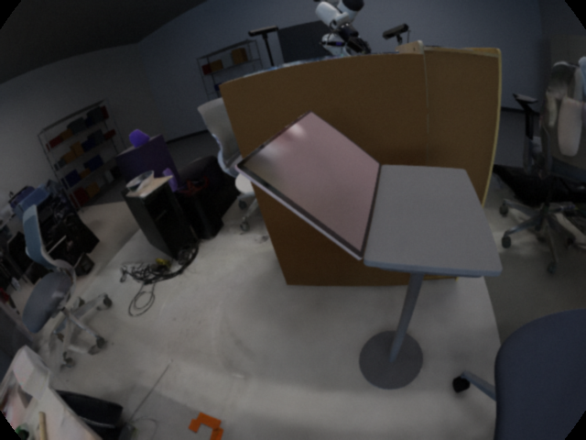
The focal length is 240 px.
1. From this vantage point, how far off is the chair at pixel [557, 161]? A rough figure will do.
approximately 24 inches
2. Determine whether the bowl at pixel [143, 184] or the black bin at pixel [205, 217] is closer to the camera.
the bowl
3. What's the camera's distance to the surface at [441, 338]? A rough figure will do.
approximately 31 inches
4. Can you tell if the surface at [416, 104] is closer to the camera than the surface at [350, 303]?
yes
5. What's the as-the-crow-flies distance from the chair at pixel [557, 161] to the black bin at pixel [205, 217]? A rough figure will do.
approximately 84 inches
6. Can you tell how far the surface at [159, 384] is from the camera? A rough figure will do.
approximately 33 inches
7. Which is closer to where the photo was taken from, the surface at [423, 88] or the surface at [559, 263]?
the surface at [423, 88]
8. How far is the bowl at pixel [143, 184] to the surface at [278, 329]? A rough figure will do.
approximately 47 inches
